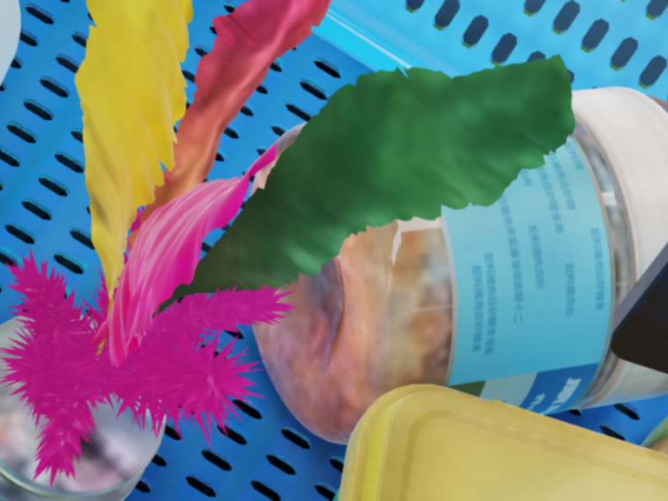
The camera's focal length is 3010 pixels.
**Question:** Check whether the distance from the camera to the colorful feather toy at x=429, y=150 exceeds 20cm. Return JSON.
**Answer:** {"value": true}

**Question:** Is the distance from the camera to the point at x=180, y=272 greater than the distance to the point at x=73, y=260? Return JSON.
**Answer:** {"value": false}

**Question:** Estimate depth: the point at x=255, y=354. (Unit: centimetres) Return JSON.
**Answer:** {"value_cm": 63.9}

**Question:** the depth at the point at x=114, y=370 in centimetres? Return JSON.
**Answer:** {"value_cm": 57.5}

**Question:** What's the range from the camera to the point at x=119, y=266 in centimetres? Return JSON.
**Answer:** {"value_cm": 55.2}

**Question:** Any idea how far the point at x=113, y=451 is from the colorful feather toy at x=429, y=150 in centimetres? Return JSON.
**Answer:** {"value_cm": 13.4}

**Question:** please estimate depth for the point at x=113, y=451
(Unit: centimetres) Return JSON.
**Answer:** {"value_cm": 59.5}

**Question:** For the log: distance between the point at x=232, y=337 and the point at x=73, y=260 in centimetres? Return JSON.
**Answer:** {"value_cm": 3.7}

